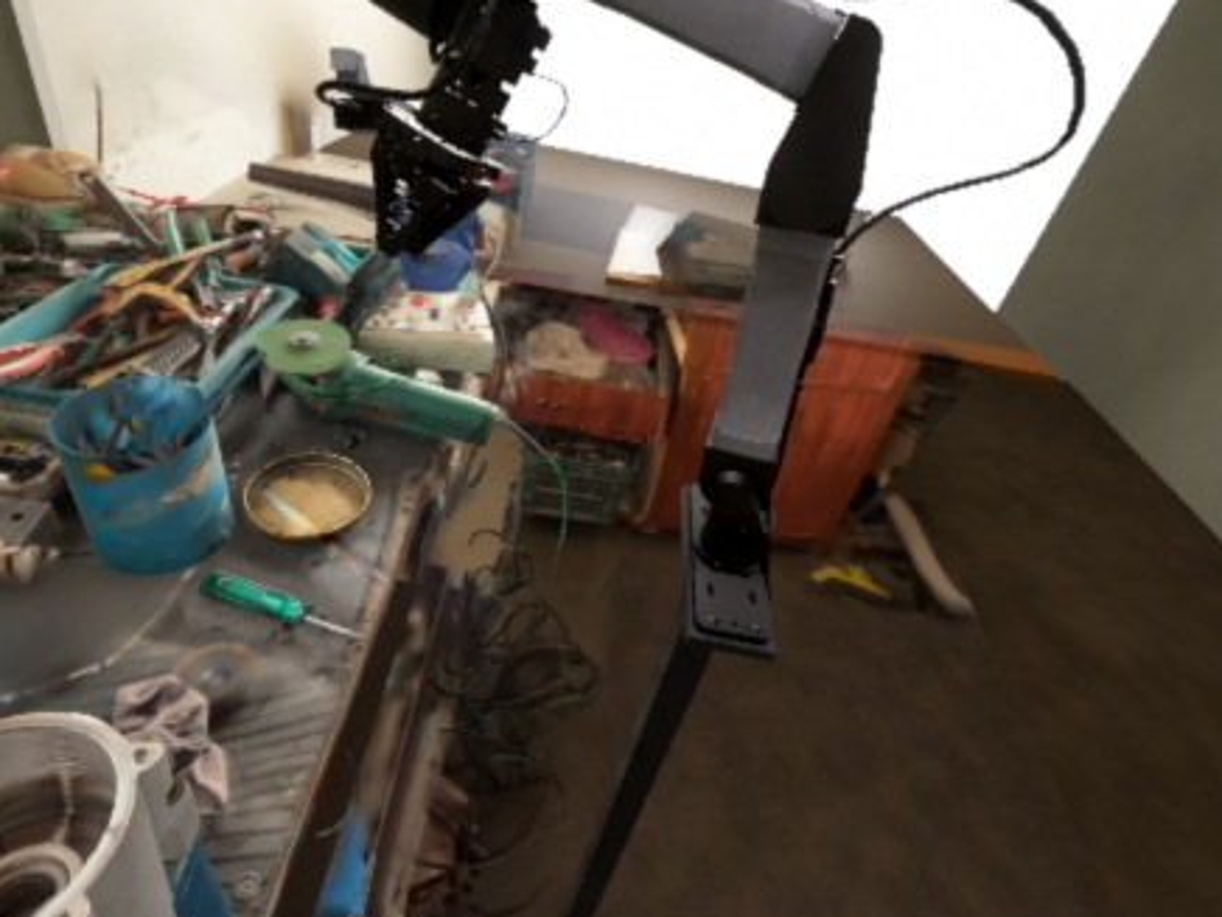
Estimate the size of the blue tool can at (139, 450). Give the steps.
Real size ≈ 16.8 cm
Opposite edges: (116, 379), (179, 568)
Size in the image = √((179 - 116)² + (568 - 379)²) = 199 px
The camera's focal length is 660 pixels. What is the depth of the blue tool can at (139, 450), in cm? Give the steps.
Depth = focal length × real size / size in the image = 660 × 16.8 / 199 = 55.7 cm
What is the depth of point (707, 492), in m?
0.600
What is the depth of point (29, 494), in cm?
55.5
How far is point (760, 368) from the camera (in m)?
0.530
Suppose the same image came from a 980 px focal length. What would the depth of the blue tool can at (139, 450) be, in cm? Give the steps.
Depth = focal length × real size / size in the image = 980 × 16.8 / 199 = 82.7 cm
